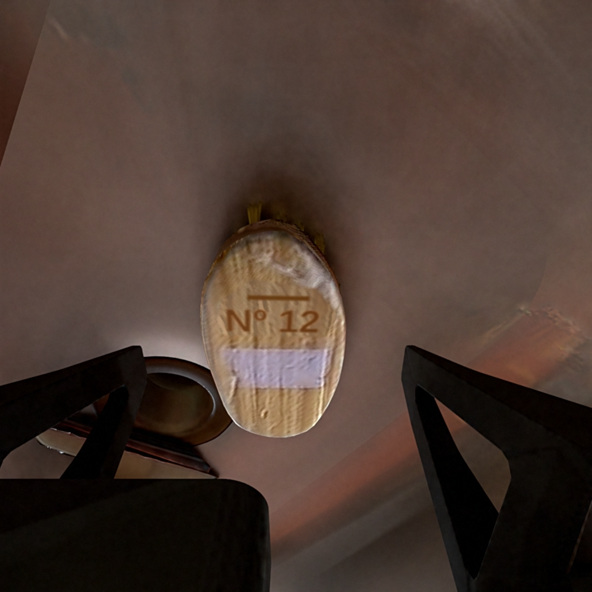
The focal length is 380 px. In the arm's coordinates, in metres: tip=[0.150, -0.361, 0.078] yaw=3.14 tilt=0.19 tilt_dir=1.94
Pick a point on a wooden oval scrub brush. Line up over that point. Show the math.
Wooden oval scrub brush: pixel (258, 285)
Where the gripper would land: (272, 315)
Gap right in the picture ≈ -0.004 m
Gap up in the picture ≈ 0.015 m
Picture right, in the arm's axes = (cos(yaw), sin(yaw)) = (cos(3.14), sin(3.14)) = (-1.000, 0.002)
Picture up, in the arm's axes = (-sin(yaw), cos(yaw)) = (-0.002, -1.000)
Move = gap right × picture right + gap up × picture up = -0.004 × (-1.000, 0.002) + 0.015 × (-0.002, -1.000) = (0.004, -0.015) m
New position = tip + move = (0.150, -0.361) + (0.004, -0.015) = (0.154, -0.376) m
Length of the move = √(0.004² + (-0.015)²) = 0.016 m
Lined up already (within 0.02 m)? 0.016 < 0.02, so yes
